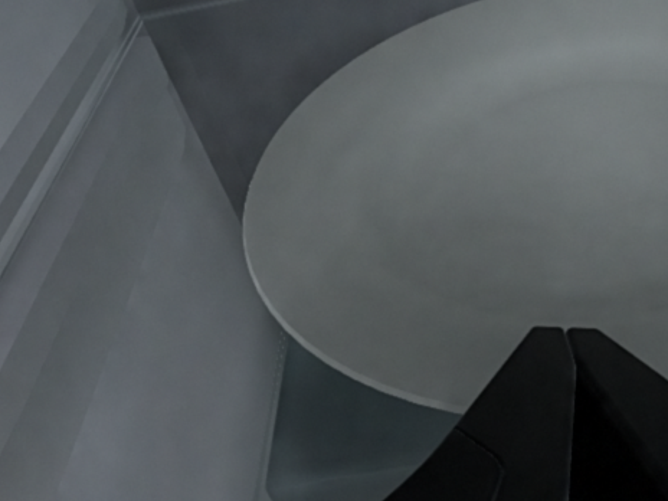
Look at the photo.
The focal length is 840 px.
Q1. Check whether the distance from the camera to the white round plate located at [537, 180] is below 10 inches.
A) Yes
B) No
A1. A

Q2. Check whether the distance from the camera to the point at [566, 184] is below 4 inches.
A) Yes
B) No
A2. B

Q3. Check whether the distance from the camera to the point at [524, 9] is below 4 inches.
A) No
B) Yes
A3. A

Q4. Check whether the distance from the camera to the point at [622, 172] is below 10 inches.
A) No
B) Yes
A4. B

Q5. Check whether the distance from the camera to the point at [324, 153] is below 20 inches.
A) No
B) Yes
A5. B

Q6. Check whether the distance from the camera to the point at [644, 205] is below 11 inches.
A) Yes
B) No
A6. A

